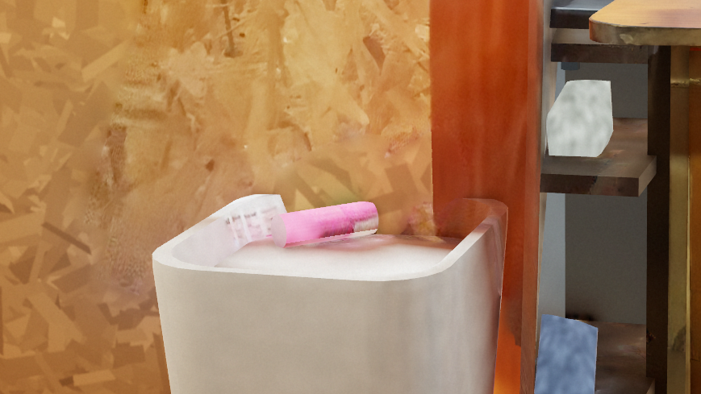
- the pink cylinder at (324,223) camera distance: 197 centimetres
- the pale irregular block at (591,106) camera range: 221 centimetres
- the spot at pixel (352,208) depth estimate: 199 centimetres
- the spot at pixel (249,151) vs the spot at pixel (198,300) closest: the spot at pixel (198,300)
